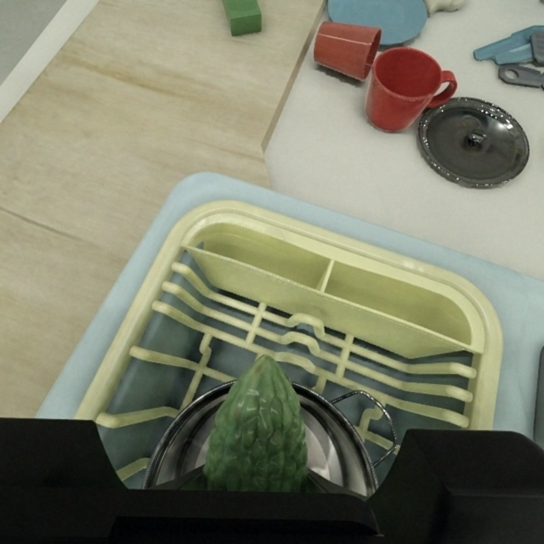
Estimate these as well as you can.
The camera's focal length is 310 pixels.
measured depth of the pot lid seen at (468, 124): 284 mm
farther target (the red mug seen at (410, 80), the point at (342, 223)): The red mug seen at (410, 80)
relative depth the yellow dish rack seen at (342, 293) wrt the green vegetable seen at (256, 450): 54 mm
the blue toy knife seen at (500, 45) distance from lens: 318 mm
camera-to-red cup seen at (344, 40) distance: 273 mm
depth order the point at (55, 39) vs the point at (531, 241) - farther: The point at (55, 39)
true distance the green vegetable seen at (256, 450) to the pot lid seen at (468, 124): 325 mm
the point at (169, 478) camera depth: 147 mm
